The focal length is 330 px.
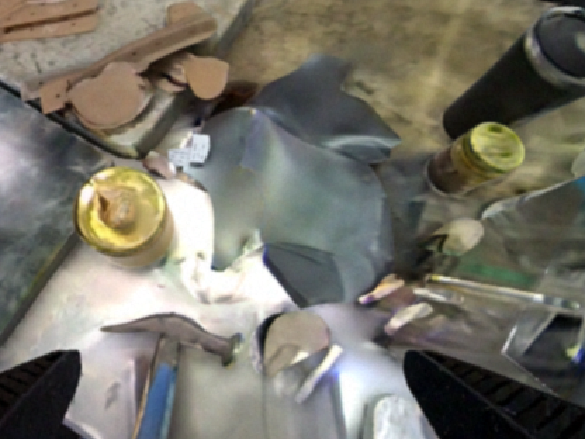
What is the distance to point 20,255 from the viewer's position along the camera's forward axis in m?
0.273

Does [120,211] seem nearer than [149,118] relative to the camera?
Yes

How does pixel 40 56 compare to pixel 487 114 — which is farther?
pixel 487 114

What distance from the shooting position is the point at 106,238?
0.838ft

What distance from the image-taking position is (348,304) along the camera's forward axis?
38.2cm

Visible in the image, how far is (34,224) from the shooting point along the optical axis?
28.4 centimetres

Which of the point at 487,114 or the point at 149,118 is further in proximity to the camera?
the point at 487,114

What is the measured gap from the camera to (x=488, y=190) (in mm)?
489

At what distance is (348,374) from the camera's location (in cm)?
35.8

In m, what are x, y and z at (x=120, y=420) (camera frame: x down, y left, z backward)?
(0.192, 0.167, -0.282)

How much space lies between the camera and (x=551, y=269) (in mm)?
428

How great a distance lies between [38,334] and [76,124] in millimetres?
230

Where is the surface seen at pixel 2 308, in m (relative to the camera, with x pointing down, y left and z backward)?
(0.087, 0.281, -0.257)

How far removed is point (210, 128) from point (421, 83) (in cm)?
31.2

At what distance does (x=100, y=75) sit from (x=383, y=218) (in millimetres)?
356

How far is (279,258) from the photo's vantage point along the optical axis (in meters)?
0.366

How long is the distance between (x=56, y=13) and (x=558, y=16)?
547 millimetres

